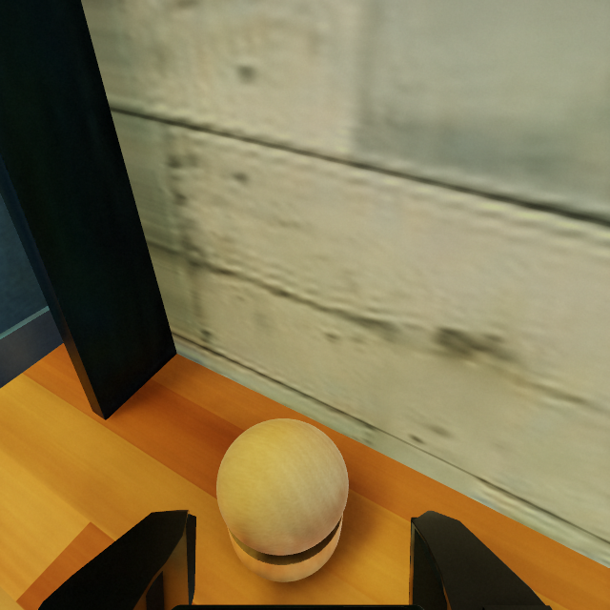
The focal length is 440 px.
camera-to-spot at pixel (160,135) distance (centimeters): 14
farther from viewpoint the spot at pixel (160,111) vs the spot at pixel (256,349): spot at pixel (256,349)
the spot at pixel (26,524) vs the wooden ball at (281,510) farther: spot at pixel (26,524)
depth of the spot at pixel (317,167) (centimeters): 12
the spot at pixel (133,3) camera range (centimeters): 12
